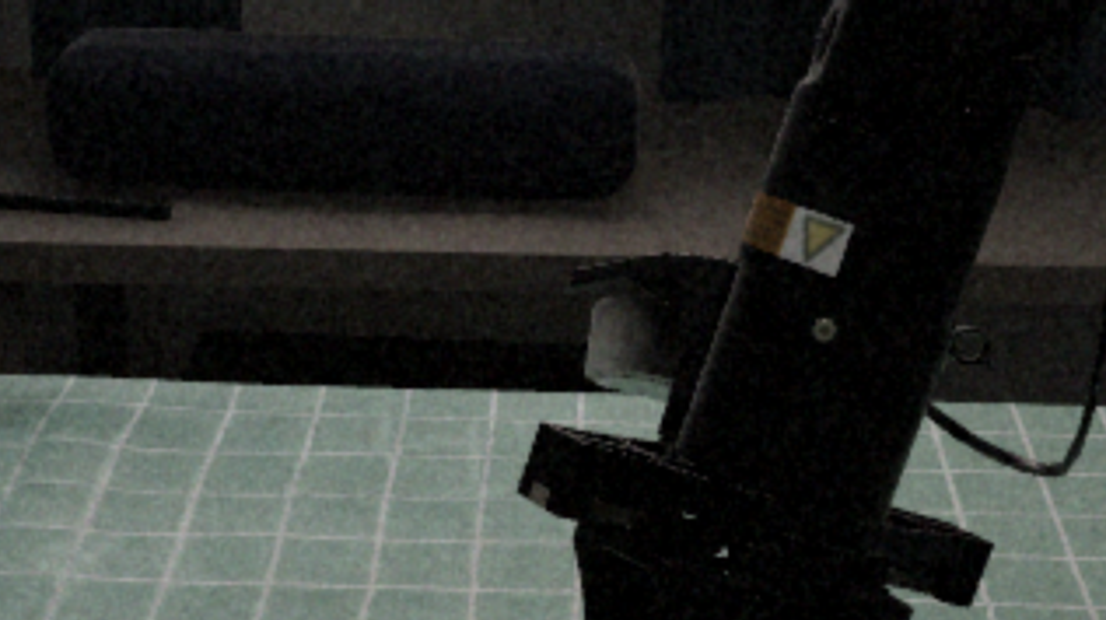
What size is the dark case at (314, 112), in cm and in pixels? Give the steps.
Actual span: about 35.4 cm
Edge pixels: (45, 103), (640, 124)
Span in pixels = sqrt((640 - 45)^2 + (124 - 103)^2) = 595 px
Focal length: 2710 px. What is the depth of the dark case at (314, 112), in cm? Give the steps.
Depth = focal length * actual span / span in pixels = 2710 * 35.4 / 595 = 161.2 cm
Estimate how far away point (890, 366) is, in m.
0.669
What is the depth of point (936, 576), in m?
0.738
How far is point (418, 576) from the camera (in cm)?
104.7
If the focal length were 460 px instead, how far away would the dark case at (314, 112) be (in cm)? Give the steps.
Depth = focal length * actual span / span in pixels = 460 * 35.4 / 595 = 27.4 cm
